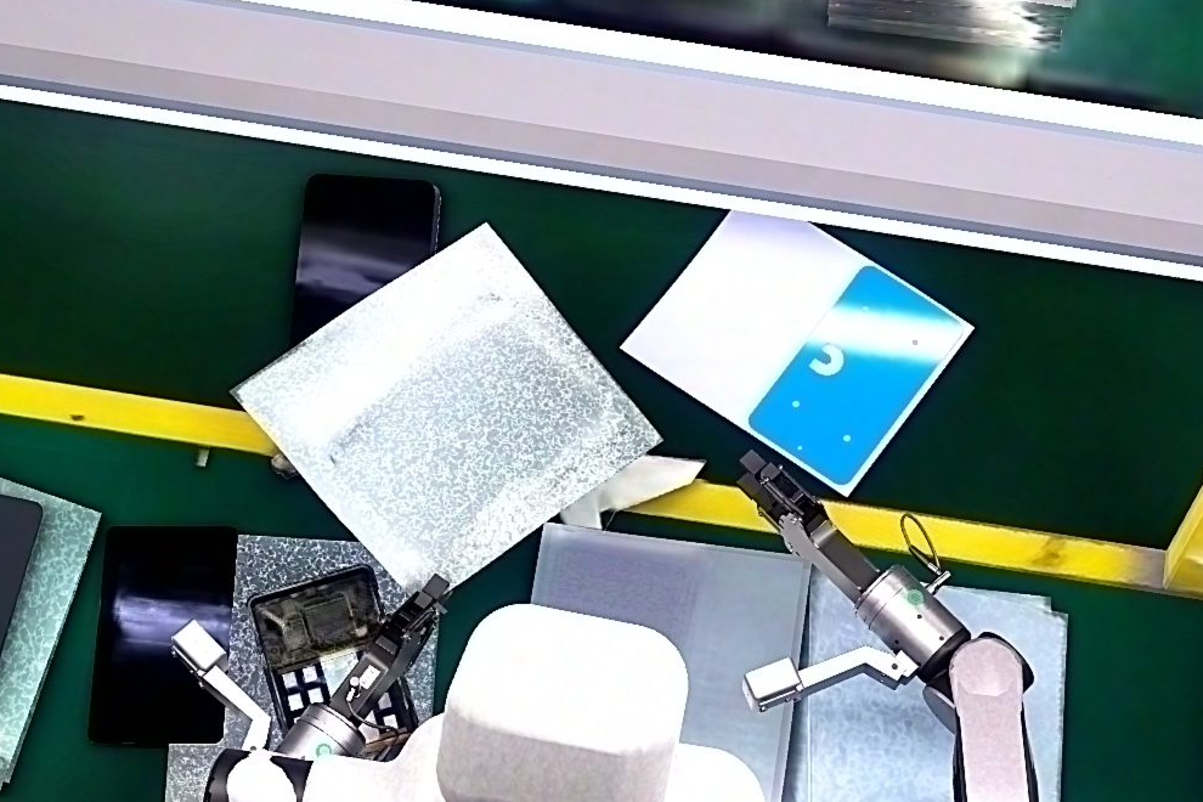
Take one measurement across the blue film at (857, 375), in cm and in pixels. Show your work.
Real size: about 10.9 cm
Edge pixels: (808, 339), (903, 410)
Apparent size = sqrt((903 - 808)^2 + (410 - 339)^2) = 119 px
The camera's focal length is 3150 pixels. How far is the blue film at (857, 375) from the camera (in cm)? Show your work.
Distance from the camera = focal length * real size / apparent size = 3150 * 10.9 / 119 = 288.5 cm
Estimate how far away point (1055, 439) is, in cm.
283.7
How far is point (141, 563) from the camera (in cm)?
274.4
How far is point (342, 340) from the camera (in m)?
2.717
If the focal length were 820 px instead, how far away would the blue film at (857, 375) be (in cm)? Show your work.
Distance from the camera = focal length * real size / apparent size = 820 * 10.9 / 119 = 75.1 cm
